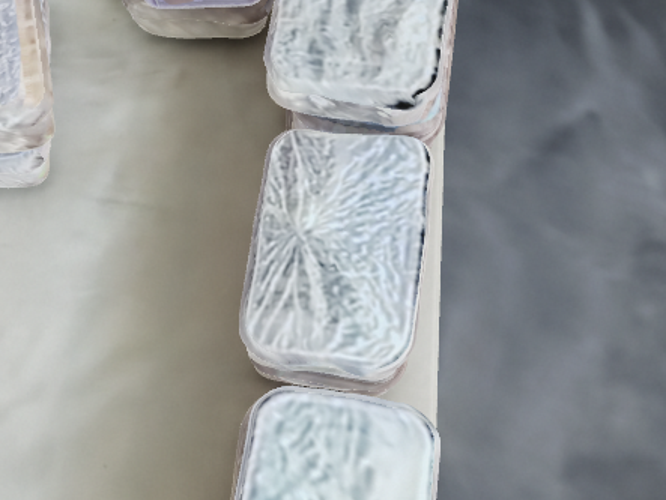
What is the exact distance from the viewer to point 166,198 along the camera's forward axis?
0.552 m

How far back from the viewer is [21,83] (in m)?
0.485

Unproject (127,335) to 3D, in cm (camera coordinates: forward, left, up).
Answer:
(52.0, 12.8, -5.3)

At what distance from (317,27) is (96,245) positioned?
0.202 m

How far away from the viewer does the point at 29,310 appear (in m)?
0.522

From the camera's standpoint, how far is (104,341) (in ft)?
1.699

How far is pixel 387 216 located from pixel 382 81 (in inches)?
2.86

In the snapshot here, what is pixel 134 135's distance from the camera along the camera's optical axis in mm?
566

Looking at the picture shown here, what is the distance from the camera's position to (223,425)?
502 mm

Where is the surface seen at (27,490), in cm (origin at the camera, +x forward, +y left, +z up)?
(48.5, 17.8, -14.0)

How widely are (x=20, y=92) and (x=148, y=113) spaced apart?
0.341 feet

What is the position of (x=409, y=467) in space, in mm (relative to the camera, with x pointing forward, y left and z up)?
(418, -38, -109)

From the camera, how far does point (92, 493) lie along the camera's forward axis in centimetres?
48.7

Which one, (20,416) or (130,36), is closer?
(20,416)

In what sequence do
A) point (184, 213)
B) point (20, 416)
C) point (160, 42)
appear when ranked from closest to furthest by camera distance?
point (20, 416) → point (184, 213) → point (160, 42)

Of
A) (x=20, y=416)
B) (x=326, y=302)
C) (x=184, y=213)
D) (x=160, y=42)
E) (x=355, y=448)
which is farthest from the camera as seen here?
(x=160, y=42)

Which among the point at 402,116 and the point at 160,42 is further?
the point at 160,42

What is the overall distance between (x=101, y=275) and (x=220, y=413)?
117 mm

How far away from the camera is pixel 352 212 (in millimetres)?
459

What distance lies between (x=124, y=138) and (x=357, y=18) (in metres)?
0.192

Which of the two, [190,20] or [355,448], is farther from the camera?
[190,20]

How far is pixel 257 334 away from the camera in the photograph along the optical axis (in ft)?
1.444

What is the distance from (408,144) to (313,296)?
0.103 metres
